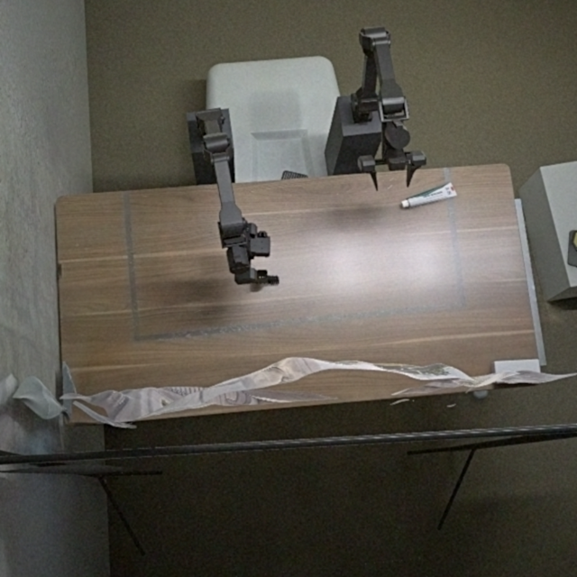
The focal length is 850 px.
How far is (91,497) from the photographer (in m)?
2.99

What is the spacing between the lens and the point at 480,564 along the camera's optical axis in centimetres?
334.5

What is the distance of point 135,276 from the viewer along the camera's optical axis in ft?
8.72

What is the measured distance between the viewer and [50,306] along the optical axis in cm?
254.3

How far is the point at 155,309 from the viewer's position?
103.84 inches

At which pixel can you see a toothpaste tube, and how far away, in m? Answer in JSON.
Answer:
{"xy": [418, 198], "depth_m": 2.726}

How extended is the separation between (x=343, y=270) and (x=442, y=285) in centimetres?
31.7

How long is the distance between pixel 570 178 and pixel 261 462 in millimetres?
1675

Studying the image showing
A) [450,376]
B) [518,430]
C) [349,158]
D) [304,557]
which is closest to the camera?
[518,430]

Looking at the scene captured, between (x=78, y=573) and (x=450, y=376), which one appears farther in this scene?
(x=78, y=573)

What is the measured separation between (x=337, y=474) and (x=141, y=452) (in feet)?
5.72

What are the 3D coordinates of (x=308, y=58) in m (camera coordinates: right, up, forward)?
(0.081, 0.920, 3.406)

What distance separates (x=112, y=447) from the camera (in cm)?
337.7

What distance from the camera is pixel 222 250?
2688 mm

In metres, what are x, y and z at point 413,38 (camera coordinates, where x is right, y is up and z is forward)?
(0.560, 1.122, 3.824)

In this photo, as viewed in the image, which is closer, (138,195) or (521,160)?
(138,195)

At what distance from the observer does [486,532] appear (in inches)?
132.79

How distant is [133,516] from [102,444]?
30.7 centimetres
